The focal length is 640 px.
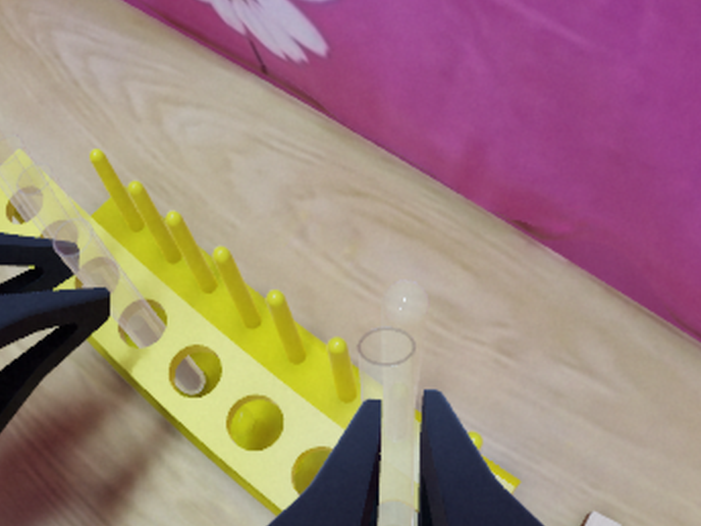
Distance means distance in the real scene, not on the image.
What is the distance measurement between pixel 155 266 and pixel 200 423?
150mm

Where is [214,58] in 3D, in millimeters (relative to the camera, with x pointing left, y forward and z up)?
(102, 450, 151)

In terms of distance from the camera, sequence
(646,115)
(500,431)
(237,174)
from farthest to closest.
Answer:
(237,174) → (500,431) → (646,115)

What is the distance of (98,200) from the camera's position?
1.292 ft

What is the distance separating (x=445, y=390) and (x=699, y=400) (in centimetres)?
14.4

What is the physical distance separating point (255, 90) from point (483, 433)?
27.4 cm

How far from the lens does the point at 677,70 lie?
22.0 centimetres

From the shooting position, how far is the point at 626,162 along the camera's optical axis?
28.6 cm

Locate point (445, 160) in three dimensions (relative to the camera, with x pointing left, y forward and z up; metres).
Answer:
(-0.051, 0.335, 0.055)

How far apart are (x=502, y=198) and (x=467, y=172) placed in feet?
0.076

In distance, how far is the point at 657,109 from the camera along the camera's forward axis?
24.5 centimetres

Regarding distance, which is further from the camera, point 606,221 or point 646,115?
point 606,221

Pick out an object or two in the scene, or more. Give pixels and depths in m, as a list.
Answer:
- clear test tube [54,204]: 0.218 m

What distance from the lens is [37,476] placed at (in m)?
0.311

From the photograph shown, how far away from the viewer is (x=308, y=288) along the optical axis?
1.173 feet

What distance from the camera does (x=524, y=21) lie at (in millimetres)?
233

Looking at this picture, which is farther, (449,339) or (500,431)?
(449,339)

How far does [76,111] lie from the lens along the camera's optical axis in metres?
0.433
